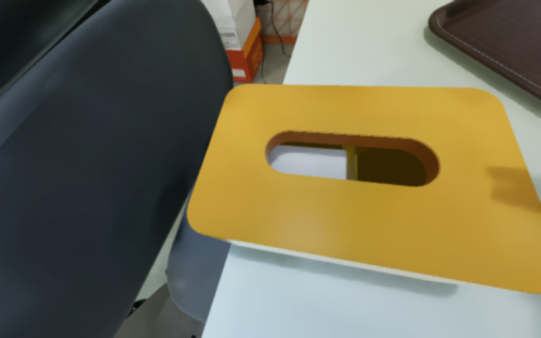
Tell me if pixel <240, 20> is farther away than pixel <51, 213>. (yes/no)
Yes.

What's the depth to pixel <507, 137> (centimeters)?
13.1 cm.

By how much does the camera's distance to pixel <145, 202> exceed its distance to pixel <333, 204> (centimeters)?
27.3 cm.

